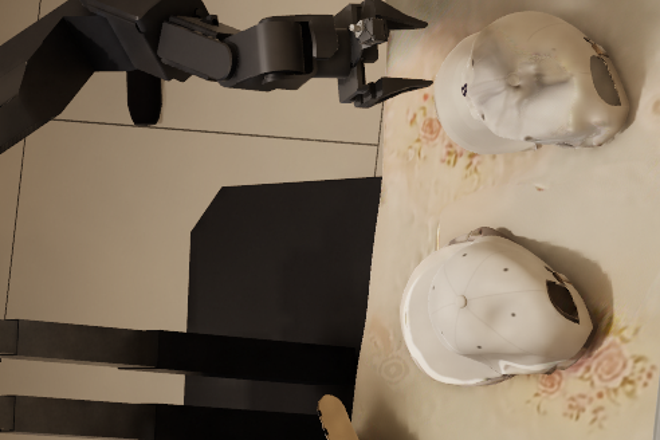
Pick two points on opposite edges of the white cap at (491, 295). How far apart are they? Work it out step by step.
Real span ≈ 16.6 cm
Endpoints: (482, 237), (504, 374)
Span in pixels = sqrt((504 - 482)^2 + (374 - 237)^2) = 139 px
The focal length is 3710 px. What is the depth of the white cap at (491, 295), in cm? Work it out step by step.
Distance = focal length * real span / span in pixels = 3710 * 16.6 / 139 = 443.1 cm
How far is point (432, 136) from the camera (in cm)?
454.1
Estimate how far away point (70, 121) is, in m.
5.824
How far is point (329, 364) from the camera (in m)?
4.966
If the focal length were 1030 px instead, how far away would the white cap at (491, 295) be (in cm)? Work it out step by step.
Distance = focal length * real span / span in pixels = 1030 * 16.6 / 139 = 123.0 cm
